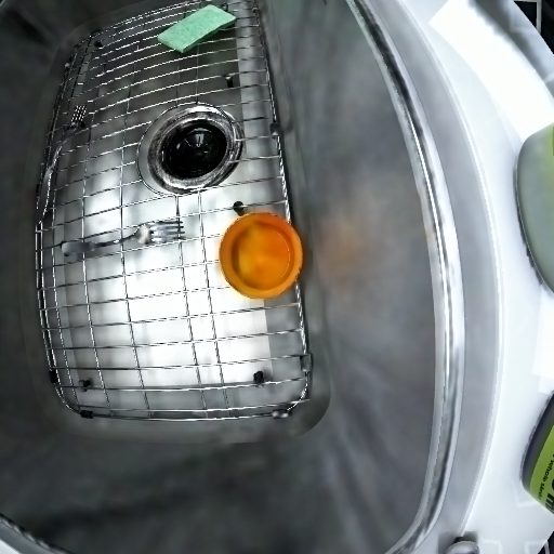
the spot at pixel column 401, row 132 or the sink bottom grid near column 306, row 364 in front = spot at pixel column 401, row 132
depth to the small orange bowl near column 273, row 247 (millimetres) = 274
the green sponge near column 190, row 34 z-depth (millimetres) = 269
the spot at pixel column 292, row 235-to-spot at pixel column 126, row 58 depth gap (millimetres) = 49
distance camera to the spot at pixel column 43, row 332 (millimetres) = 272
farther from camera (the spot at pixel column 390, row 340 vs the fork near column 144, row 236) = fork near column 144, row 236
